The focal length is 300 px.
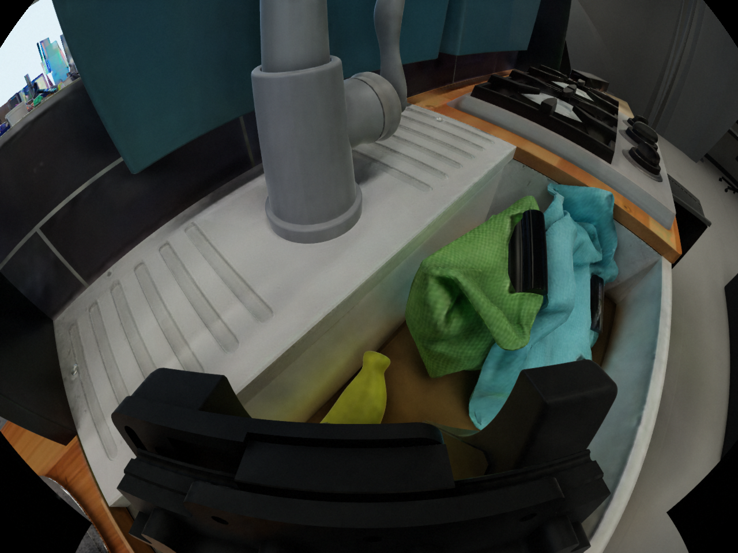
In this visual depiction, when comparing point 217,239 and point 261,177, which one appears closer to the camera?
point 217,239

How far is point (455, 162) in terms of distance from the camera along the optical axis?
0.18m

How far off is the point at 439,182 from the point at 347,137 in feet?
0.24

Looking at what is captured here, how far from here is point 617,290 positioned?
0.654 feet

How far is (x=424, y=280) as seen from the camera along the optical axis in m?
0.13

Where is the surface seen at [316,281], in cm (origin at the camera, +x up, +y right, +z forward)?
(-0.2, -2.2, 12.3)

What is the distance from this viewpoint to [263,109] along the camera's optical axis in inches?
3.62

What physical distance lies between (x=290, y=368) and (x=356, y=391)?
0.186 ft

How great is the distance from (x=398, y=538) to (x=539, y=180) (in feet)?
0.81

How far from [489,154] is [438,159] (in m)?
0.04

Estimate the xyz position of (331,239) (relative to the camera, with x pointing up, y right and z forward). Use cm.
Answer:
(1.7, -1.7, 13.8)

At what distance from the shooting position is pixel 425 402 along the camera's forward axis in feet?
0.58

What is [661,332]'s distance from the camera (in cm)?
11.6

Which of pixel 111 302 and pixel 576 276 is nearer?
pixel 111 302

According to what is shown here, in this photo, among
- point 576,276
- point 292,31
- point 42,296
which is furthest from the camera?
point 576,276

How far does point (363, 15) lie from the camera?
0.405 ft

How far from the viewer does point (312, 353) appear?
0.13 m

